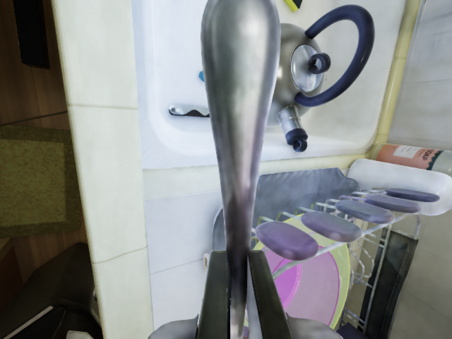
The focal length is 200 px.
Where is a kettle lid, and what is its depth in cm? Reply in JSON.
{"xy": [308, 67], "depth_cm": 33.0}
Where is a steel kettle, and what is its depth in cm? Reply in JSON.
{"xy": [289, 105], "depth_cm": 35.3}
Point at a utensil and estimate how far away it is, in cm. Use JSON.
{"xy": [189, 113], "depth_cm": 39.1}
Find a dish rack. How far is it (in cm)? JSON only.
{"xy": [286, 195], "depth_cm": 30.6}
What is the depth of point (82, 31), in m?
0.163
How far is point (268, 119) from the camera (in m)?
0.385
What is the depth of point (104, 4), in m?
0.168
